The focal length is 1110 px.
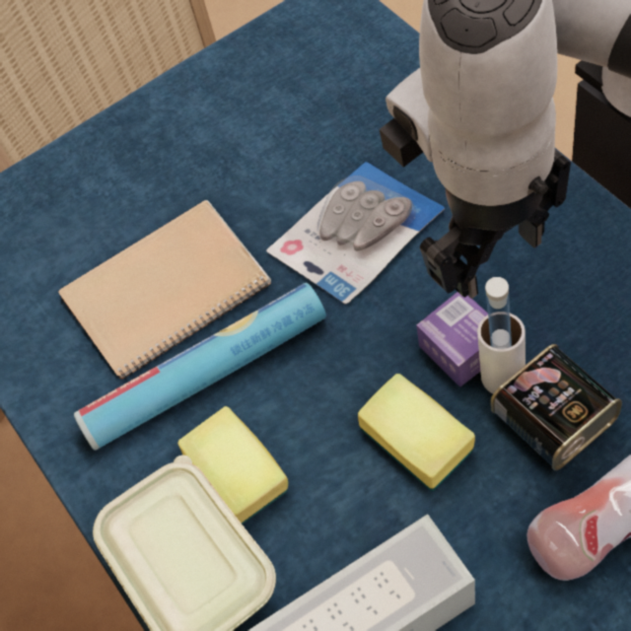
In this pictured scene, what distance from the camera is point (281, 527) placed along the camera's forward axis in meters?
1.135

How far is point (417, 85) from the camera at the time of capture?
0.819 m

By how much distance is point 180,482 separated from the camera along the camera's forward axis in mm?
1115

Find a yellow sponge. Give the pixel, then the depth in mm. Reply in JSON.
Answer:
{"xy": [403, 420], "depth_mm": 1140}

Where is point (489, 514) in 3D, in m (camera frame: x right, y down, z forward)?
(0.174, 0.199, 1.110)

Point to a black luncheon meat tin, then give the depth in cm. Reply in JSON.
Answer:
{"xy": [556, 426], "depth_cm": 109.7}

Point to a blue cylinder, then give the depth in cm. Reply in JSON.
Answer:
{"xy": [253, 338], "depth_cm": 121.4}

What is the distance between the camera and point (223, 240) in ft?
4.362

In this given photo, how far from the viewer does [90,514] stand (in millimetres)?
1175

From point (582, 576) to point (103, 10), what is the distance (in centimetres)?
125.8

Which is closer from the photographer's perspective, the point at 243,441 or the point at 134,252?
the point at 243,441

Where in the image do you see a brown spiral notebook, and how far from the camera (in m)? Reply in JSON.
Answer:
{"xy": [183, 280], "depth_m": 1.306}

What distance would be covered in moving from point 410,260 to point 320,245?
10.9 centimetres

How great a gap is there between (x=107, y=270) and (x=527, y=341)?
50.2 centimetres

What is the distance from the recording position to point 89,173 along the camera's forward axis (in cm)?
143.3

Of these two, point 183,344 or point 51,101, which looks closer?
point 183,344

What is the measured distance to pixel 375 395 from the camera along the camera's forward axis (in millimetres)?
1160

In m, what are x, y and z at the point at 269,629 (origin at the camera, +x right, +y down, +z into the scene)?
(-0.042, 0.287, 1.015)

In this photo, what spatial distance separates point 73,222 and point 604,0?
85.3 centimetres

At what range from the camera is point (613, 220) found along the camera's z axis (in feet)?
4.181

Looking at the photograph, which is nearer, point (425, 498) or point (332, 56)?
point (425, 498)
